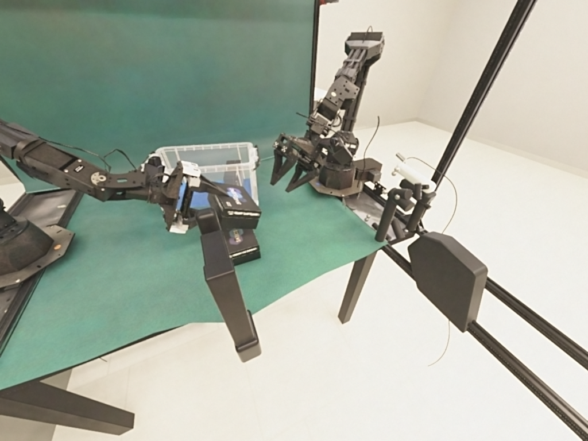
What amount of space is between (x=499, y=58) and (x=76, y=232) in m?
1.097

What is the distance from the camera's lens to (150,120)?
798 millimetres

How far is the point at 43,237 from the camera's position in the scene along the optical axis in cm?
52.9

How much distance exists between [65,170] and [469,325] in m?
0.776

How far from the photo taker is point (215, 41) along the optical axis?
2.435ft

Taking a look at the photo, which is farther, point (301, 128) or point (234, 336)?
point (301, 128)

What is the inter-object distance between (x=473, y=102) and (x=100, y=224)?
1031mm

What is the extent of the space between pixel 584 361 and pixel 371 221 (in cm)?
47.7

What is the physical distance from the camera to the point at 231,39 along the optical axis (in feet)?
2.485

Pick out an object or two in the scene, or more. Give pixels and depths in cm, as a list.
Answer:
- black box (251,225): 50.4 cm

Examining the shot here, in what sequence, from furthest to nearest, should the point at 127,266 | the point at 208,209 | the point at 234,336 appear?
1. the point at 127,266
2. the point at 234,336
3. the point at 208,209

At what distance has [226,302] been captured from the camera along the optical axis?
0.291 meters

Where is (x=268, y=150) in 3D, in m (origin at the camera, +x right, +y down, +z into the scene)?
(-0.124, -0.341, 1.023)

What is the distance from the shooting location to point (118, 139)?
792 millimetres

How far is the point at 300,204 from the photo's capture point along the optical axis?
2.458 feet

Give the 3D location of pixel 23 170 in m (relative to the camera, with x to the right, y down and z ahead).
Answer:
(-0.432, -0.080, 0.336)

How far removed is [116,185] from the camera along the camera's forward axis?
0.367 meters

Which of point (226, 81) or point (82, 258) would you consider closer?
point (82, 258)
